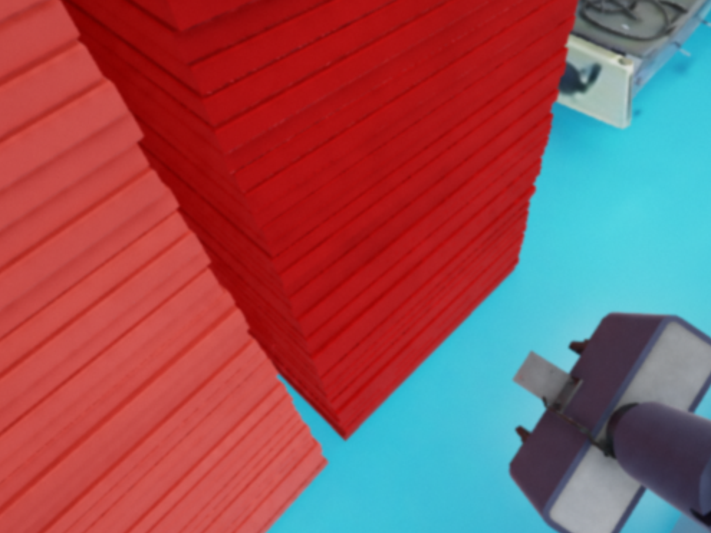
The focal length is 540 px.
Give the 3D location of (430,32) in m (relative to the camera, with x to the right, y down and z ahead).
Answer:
(0.075, -0.233, 0.535)

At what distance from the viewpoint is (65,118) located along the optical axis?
1.099ft

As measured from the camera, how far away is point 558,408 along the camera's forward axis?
1.219 feet

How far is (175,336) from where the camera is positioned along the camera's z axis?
20.77 inches

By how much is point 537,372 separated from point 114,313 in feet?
1.106

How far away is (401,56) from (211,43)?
210 mm

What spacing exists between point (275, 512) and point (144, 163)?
2.565ft

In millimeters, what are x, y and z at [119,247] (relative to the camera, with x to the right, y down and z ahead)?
(-178, -14, 426)

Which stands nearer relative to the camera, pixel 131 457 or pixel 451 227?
pixel 131 457

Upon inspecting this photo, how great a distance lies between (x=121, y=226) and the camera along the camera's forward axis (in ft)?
1.365

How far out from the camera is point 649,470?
0.827 feet

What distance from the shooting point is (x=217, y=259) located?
82.4cm

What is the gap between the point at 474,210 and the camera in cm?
87.9

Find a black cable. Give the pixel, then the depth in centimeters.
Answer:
[609, 10], 149.4 centimeters

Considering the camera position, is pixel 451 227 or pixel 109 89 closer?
pixel 109 89

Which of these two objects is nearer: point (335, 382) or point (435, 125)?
point (435, 125)

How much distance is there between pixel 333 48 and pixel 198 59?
0.124 m

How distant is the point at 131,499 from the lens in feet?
1.989
